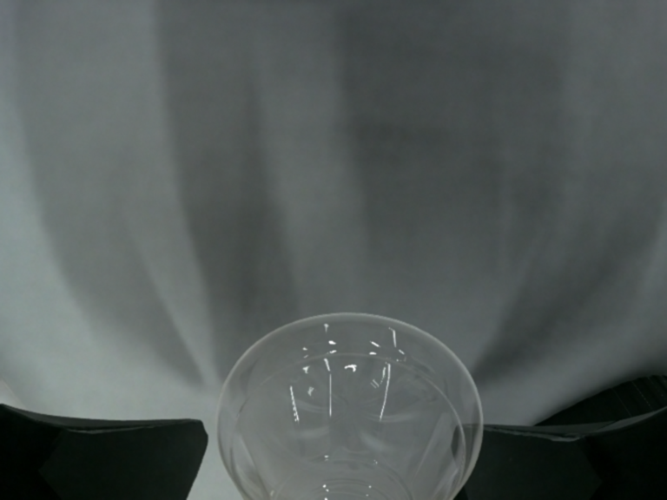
Query: Left or right: which way must the jaws travel to line up with pixel (238, 207)?
Result: Left, judging by the image.
Query: Let me know the depth of pixel (75, 381). [cm] Round it.
Result: Looks like 13 centimeters.
Query: I need to center on pixel (75, 381). Shift left or right?
Result: Going by the photo, left.
Query: What left-right and up-down translation of the end effector aligns it with pixel (392, 193), leaving depth alone (cm)? Round it.
Result: Roughly 2 centimeters to the right and 7 centimeters up.
Query: In the gripper frame, how far must I translate up or down so I'm aligned with pixel (238, 207) (cm)? Round it.
Result: Go 7 centimeters up.
